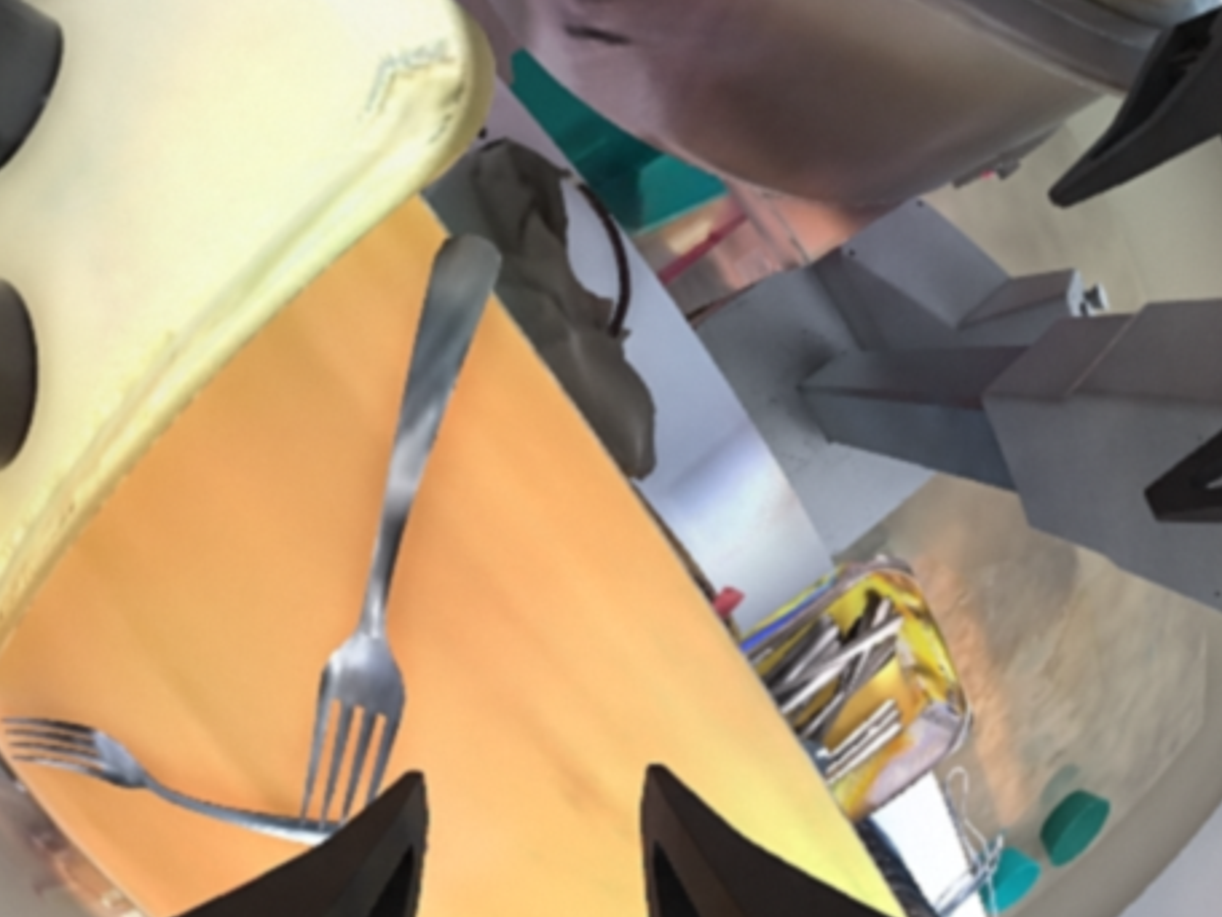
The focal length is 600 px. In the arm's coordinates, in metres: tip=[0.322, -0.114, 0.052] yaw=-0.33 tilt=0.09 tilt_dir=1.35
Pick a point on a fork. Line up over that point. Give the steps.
Fork: at (352, 685)
Going straight down, the gripper lands at: (539, 660)
Offset right in the picture: about -0.055 m
Offset up in the picture: about -0.010 m
Picture right, in the arm's axes = (cos(yaw), sin(yaw)) = (cos(-0.33), sin(-0.33)) = (0.946, -0.324)
Picture up, in the arm's axes = (-sin(yaw), cos(yaw)) = (0.324, 0.946)
Move = offset right * picture right + offset up * picture up = -0.055 * (0.946, -0.324) + (-0.010) * (0.324, 0.946) = (-0.055, 0.008) m
Target = tip + move = (0.322, -0.114) + (-0.055, 0.008) = (0.267, -0.106) m
Length of the move = sqrt((-0.055)^2 + 0.008^2) = 0.056 m
Lined up before moving (within 0.02 m)? 0.056 >= 0.02, so no
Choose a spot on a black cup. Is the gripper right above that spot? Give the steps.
Black cup: at (9, 49)
Going straight down, the gripper lands at: (539, 660)
Offset right in the picture: about -0.171 m
Offset up in the picture: about 0.192 m
Picture right, in the arm's axes = (cos(yaw), sin(yaw)) = (cos(-0.33), sin(-0.33)) = (0.946, -0.324)
Picture up, in the arm's axes = (-sin(yaw), cos(yaw)) = (0.324, 0.946)
Move = offset right * picture right + offset up * picture up = -0.171 * (0.946, -0.324) + 0.192 * (0.324, 0.946) = (-0.100, 0.237) m
Target = tip + move = (0.322, -0.114) + (-0.100, 0.237) = (0.222, 0.123) m
Length of the move = sqrt((-0.100)^2 + 0.237^2) = 0.257 m
Lined up (within 0.02 m)? 0.257 >= 0.02, so no
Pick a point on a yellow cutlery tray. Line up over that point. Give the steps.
Yellow cutlery tray: at (917, 668)
Going straight down, the gripper lands at: (539, 660)
Offset right in the picture: about 0.303 m
Offset up in the picture: about -0.136 m
Picture right, in the arm's axes = (cos(yaw), sin(yaw)) = (cos(-0.33), sin(-0.33)) = (0.946, -0.324)
Picture up, in the arm's axes = (-sin(yaw), cos(yaw)) = (0.324, 0.946)
Move = offset right * picture right + offset up * picture up = 0.303 * (0.946, -0.324) + (-0.136) * (0.324, 0.946) = (0.243, -0.227) m
Target = tip + move = (0.322, -0.114) + (0.243, -0.227) = (0.565, -0.341) m
Length of the move = sqrt(0.243^2 + (-0.227)^2) = 0.333 m
Lined up before moving (within 0.02 m)? 0.333 >= 0.02, so no
